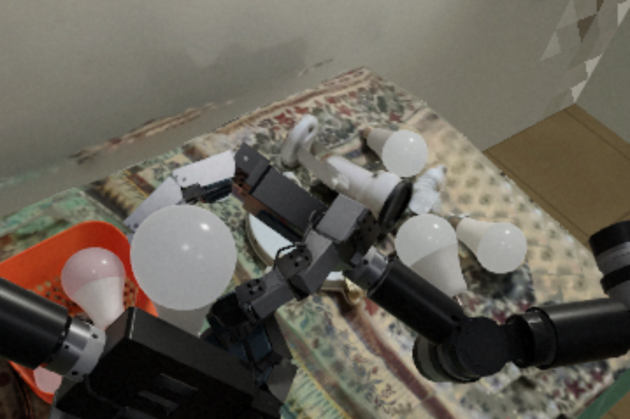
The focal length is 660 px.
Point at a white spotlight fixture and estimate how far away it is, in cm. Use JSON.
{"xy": [372, 193], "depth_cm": 112.7}
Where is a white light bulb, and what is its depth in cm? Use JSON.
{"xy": [199, 255], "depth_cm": 51.4}
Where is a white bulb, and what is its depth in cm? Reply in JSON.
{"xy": [402, 158], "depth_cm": 122.6}
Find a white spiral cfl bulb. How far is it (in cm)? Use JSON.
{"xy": [432, 186], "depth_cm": 121.4}
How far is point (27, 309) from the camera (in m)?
0.460
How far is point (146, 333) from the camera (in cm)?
49.1
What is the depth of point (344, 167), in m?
1.172
